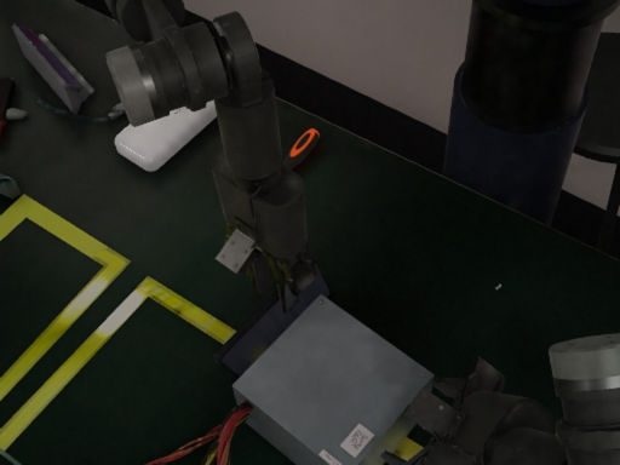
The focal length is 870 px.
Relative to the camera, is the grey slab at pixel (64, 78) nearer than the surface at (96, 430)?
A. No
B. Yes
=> A. No
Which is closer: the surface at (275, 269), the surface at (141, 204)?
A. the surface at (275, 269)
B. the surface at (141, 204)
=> A. the surface at (275, 269)
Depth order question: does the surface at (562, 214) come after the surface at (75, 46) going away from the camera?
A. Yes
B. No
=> A. Yes
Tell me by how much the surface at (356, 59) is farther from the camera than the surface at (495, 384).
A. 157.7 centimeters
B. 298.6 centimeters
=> A. 157.7 centimeters
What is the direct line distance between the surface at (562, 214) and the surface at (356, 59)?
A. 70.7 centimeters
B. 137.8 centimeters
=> A. 70.7 centimeters
